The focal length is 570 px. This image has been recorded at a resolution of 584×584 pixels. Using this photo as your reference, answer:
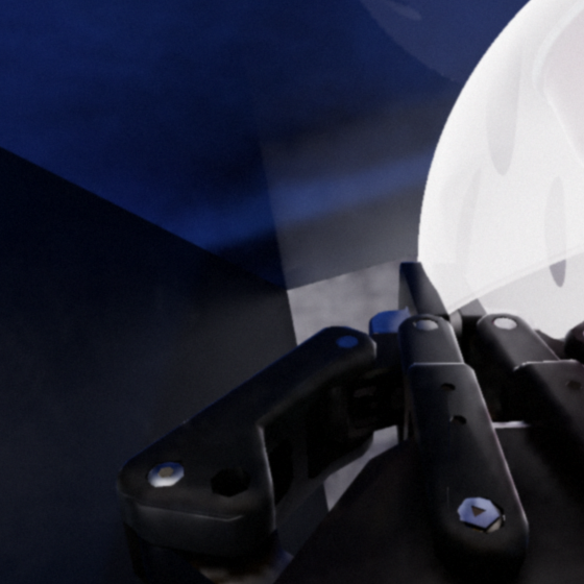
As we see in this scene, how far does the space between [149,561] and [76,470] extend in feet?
0.362

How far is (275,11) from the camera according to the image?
15.3cm

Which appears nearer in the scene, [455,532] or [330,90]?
[455,532]

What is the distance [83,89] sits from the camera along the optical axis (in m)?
0.172

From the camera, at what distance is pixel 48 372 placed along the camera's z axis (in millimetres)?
188

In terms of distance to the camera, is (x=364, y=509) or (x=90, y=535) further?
(x=90, y=535)

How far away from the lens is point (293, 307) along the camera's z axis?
42.6 centimetres

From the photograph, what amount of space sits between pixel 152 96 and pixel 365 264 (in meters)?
0.244

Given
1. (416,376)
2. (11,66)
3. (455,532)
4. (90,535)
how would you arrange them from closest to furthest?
1. (455,532)
2. (416,376)
3. (11,66)
4. (90,535)

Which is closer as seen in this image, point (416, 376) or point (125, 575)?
point (416, 376)

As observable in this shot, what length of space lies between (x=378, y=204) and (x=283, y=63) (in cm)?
13.6

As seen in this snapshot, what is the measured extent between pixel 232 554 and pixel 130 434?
0.144 m

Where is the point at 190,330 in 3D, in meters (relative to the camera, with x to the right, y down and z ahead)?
(-0.048, 0.018, 0.279)

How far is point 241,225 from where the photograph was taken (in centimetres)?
29.4

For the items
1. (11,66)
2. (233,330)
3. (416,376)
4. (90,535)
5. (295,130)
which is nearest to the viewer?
(416,376)

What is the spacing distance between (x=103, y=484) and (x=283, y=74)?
0.146m

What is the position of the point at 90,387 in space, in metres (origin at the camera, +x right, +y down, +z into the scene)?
(-0.069, 0.033, 0.204)

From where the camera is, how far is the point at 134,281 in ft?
0.804

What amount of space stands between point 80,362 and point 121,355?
0.076ft

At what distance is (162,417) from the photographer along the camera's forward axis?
0.783 ft

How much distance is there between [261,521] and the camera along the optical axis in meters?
0.083

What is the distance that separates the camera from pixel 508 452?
92mm

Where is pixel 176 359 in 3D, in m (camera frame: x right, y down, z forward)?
(-0.051, 0.030, 0.260)
